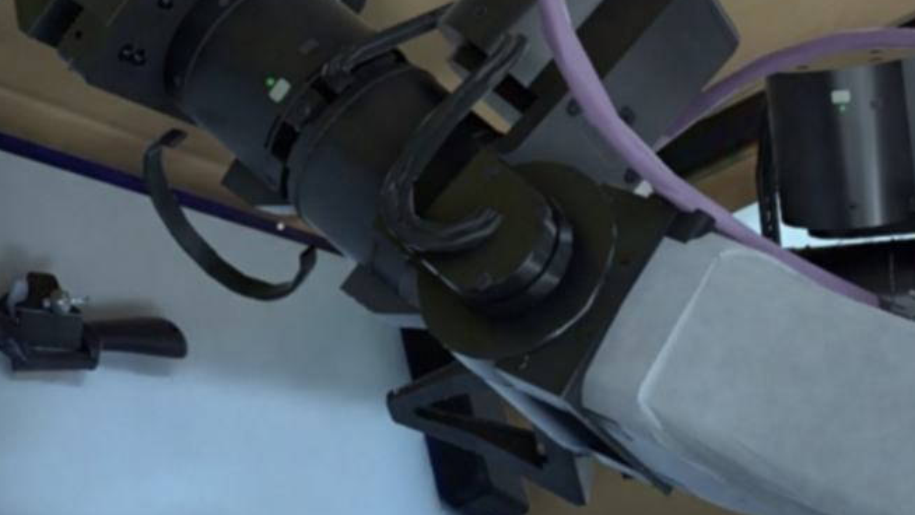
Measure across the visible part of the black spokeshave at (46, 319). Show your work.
Actual span ≈ 4.5 cm
Endpoints: (46, 272), (46, 380)
Apparent span = 380 - 272 = 108 px
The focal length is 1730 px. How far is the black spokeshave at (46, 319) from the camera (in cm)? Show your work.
Distance from the camera = focal length × actual span / apparent span = 1730 × 4.5 / 108 = 72.1 cm
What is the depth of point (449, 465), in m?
1.050
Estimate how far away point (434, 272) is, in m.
0.438
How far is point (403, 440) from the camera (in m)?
1.040
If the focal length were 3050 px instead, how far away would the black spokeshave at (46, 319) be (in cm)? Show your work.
Distance from the camera = focal length × actual span / apparent span = 3050 × 4.5 / 108 = 127.1 cm
